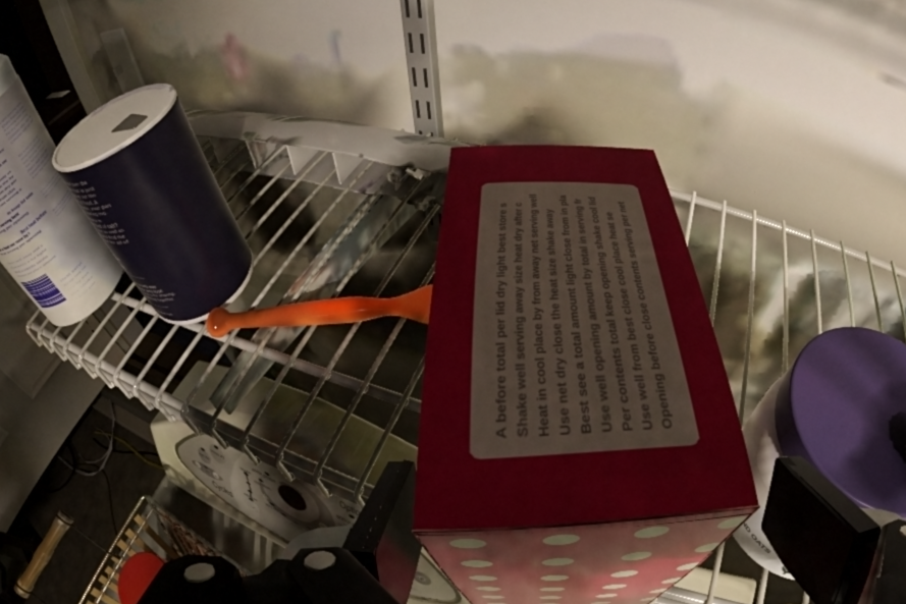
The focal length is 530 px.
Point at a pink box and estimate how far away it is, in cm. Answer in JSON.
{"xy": [534, 370], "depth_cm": 11.0}
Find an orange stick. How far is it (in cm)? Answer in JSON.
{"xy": [282, 317], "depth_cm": 29.7}
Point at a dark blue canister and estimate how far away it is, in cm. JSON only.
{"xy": [123, 181], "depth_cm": 21.2}
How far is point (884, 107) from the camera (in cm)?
27.9
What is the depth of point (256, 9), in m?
0.377
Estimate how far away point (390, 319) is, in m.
0.730
